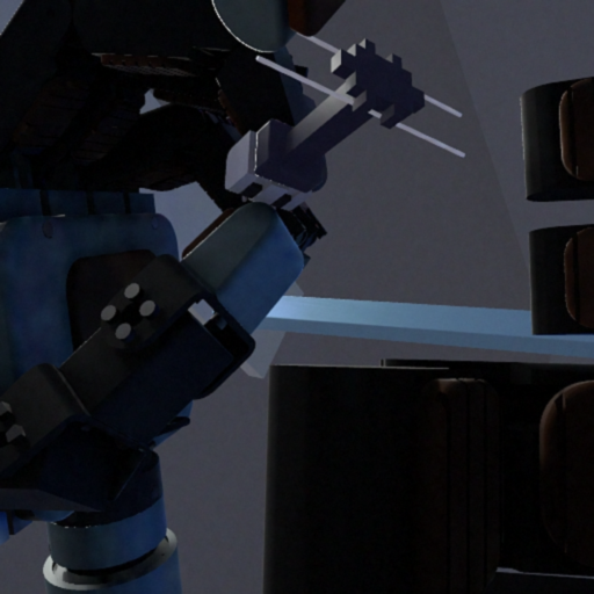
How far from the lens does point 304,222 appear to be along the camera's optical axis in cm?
22.4

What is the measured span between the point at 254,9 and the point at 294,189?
0.07 metres

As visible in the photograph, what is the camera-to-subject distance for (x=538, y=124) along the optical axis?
0.381 ft

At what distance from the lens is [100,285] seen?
0.21 m

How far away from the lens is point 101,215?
21.9cm

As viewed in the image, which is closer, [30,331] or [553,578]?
[553,578]

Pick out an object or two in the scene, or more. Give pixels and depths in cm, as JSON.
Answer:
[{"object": "grey component", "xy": [263, 160], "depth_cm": 14.0}]

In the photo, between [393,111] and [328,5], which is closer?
[328,5]

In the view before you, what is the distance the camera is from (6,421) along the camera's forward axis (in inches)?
5.40

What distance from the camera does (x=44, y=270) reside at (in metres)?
0.19

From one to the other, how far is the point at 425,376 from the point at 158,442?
0.21 meters

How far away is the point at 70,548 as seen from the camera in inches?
8.60

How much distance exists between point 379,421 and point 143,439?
0.12 metres

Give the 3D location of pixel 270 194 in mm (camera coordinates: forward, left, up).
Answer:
(149, 6, 24)

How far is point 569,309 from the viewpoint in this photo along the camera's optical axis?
0.368ft

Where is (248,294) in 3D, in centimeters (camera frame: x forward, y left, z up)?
(15.0, 1.1, 0.1)

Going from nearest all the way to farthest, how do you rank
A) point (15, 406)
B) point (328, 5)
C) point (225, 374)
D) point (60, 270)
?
point (328, 5), point (15, 406), point (225, 374), point (60, 270)
